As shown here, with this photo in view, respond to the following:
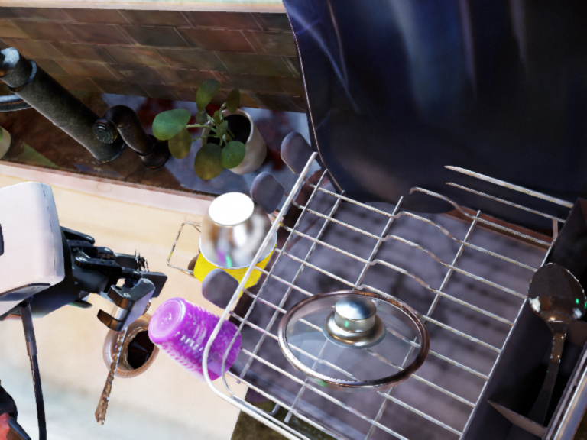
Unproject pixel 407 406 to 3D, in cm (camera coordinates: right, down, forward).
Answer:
(11.5, 18.9, 76.9)

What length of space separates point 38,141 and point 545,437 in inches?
36.18

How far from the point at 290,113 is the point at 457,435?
1.597 ft

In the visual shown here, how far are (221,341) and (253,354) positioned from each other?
0.047m

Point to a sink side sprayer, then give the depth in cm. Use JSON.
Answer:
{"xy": [139, 140], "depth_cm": 105.1}

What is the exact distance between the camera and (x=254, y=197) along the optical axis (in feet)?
2.769

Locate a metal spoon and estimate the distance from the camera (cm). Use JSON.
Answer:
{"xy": [549, 283], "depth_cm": 64.2}

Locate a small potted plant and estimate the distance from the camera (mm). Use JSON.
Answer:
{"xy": [235, 145], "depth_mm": 933}

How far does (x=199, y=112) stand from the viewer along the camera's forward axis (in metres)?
0.894

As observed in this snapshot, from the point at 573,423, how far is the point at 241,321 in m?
0.380

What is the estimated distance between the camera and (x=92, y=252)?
0.614 metres

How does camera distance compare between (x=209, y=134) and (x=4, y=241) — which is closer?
(x=4, y=241)

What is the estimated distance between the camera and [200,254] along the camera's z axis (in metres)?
1.071

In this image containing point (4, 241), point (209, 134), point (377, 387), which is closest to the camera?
point (4, 241)

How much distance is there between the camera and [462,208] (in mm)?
857

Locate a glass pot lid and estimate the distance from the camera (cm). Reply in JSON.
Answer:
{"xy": [362, 333], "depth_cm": 74.7}

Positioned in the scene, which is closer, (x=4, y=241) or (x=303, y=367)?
(x=4, y=241)

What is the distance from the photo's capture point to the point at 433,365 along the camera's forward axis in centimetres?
81.7

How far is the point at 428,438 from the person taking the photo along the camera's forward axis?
2.589 feet

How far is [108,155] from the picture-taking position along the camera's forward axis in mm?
1131

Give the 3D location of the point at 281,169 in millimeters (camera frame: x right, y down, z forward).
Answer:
(-16, -68, 1012)
